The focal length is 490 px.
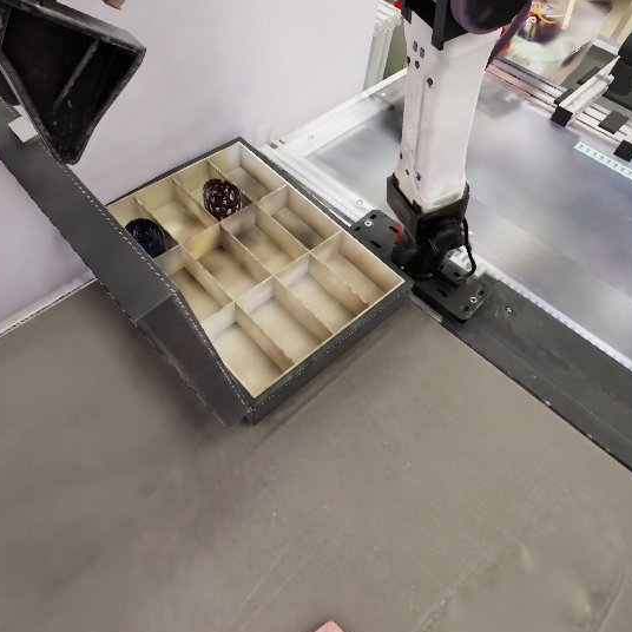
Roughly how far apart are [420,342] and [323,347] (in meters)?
0.141

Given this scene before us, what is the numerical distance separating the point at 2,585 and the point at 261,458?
247 millimetres

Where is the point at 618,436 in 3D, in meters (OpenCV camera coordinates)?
(0.339, 0.135, 0.564)

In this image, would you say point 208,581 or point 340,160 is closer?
point 208,581

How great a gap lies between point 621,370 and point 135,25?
2.211 feet

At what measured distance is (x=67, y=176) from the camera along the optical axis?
303mm

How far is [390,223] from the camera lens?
2.260 feet

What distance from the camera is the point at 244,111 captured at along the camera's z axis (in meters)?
0.697

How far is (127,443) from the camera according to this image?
0.509 m

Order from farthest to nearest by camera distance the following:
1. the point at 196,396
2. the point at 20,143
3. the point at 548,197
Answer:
1. the point at 548,197
2. the point at 196,396
3. the point at 20,143

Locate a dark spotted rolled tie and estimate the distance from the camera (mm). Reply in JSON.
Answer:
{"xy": [226, 201], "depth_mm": 629}

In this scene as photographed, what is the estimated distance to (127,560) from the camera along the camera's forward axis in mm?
453

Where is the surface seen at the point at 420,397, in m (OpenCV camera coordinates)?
(0.119, 0.093, 0.570)

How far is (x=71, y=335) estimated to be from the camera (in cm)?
56.9

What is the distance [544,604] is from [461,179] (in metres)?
0.410

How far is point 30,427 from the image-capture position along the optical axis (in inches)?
20.02

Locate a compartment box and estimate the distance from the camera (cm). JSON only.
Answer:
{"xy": [241, 342], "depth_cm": 57.9}

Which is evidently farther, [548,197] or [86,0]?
[548,197]

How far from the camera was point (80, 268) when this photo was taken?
25.76 inches
